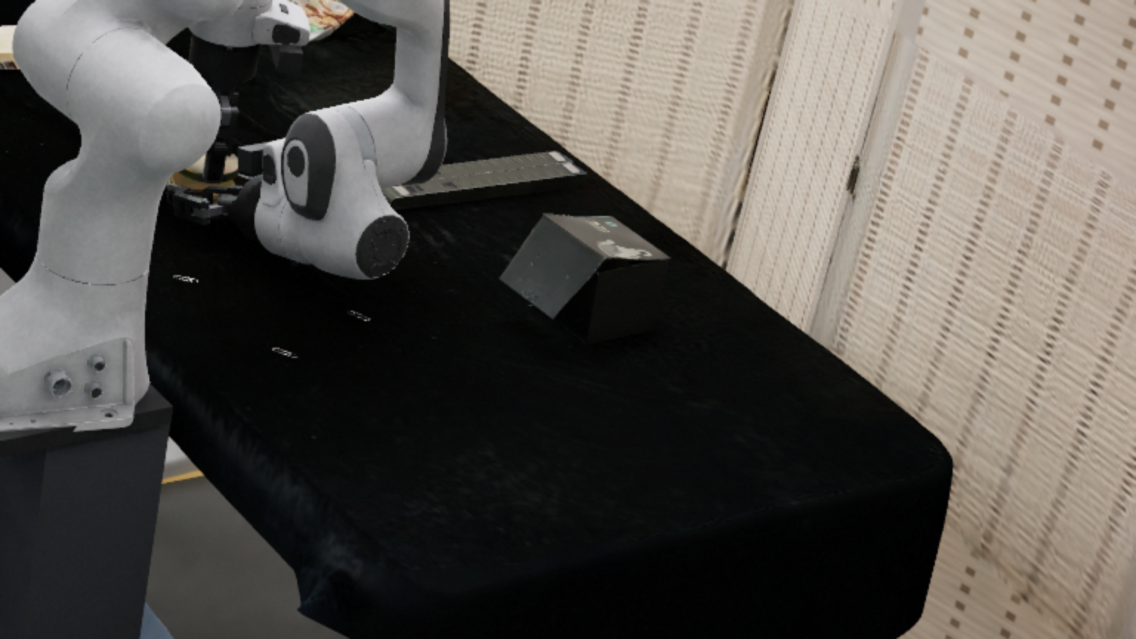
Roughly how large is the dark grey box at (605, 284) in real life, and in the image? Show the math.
Actual size ≈ 17.3 cm
Endpoints: (529, 232), (656, 320)
Size in the image = sqrt((656 - 529)^2 + (320 - 232)^2) = 155 px
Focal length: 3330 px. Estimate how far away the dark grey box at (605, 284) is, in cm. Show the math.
Distance = focal length * actual size / size in the image = 3330 * 17.3 / 155 = 371.7 cm
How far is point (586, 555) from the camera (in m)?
3.23
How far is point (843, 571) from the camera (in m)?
3.47
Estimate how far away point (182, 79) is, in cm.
309.0
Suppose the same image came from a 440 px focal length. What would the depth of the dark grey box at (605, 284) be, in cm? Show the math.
Distance = focal length * actual size / size in the image = 440 * 17.3 / 155 = 49.1 cm
